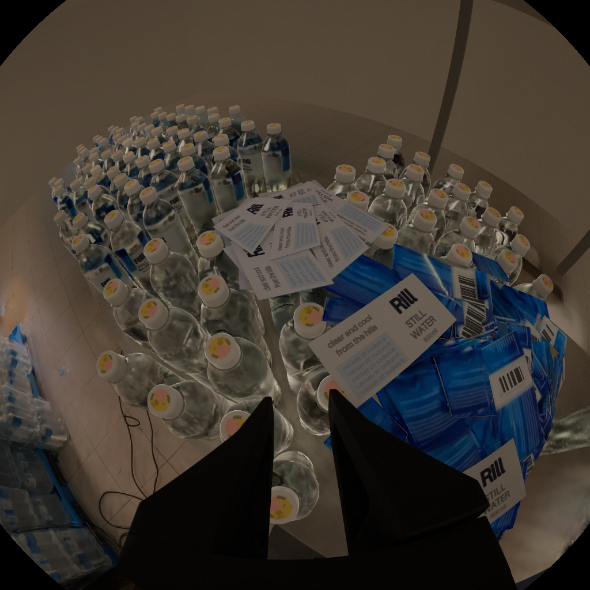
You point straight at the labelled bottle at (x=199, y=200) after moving 0.170 metres left and 0.099 metres up.
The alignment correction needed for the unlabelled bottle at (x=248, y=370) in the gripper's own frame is 0.042 metres left and 0.057 metres down.
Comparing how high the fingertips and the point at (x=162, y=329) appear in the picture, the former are lower.
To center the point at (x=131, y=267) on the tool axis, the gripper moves 0.272 metres left and 0.000 metres up.
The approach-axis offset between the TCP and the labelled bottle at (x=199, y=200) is 0.373 metres.
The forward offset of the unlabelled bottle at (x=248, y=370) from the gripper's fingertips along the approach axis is 0.101 metres.
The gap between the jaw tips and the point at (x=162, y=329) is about 0.184 metres.
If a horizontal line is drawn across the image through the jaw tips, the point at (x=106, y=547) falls below it.
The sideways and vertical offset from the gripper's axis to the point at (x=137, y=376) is 0.158 metres left and 0.068 metres down.
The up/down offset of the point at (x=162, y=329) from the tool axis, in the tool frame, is 0.030 metres down.
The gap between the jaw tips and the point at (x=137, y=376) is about 0.196 metres.
